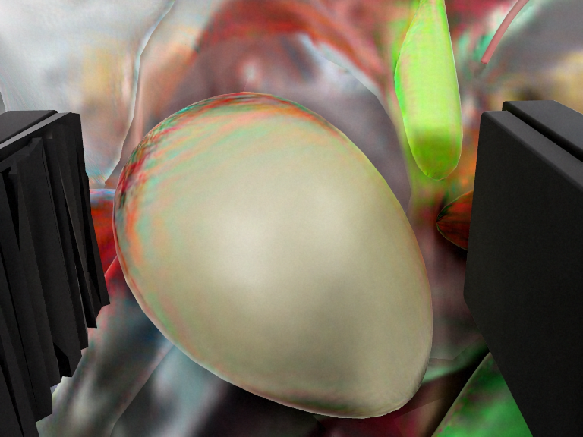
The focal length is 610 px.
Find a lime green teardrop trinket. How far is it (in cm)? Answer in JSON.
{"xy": [440, 121], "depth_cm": 10.0}
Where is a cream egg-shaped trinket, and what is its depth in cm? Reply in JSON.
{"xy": [232, 287], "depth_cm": 7.7}
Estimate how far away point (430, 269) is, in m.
0.10
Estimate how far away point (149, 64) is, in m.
0.14
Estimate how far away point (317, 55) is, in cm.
9.9
